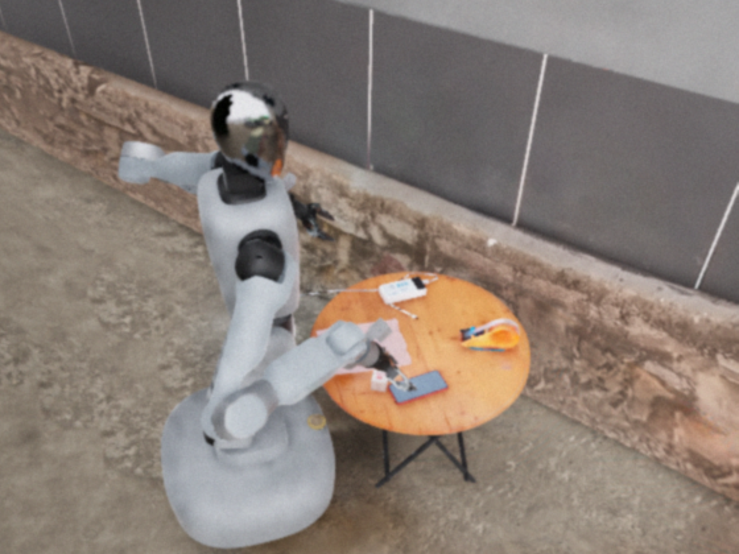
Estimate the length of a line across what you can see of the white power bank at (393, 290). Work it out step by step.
True span ≈ 12.5 cm
Edges: (379, 286), (415, 297)
Span in pixels = sqrt((415 - 379)^2 + (297 - 286)^2) = 38 px
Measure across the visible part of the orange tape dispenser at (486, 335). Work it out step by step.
True span ≈ 17.8 cm
Edges: (459, 335), (518, 335)
Span in pixels = 518 - 459 = 59 px
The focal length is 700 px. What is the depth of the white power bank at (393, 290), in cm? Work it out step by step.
Depth = focal length * true span / span in pixels = 700 * 12.5 / 38 = 230.3 cm
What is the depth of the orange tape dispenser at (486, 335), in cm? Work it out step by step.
Depth = focal length * true span / span in pixels = 700 * 17.8 / 59 = 211.2 cm
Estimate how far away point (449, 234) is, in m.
2.58
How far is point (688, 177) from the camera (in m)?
2.01
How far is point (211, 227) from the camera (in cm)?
160.7
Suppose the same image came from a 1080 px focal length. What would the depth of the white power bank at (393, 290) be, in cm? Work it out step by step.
Depth = focal length * true span / span in pixels = 1080 * 12.5 / 38 = 355.3 cm
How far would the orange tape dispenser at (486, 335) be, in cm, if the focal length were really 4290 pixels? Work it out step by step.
Depth = focal length * true span / span in pixels = 4290 * 17.8 / 59 = 1294.3 cm
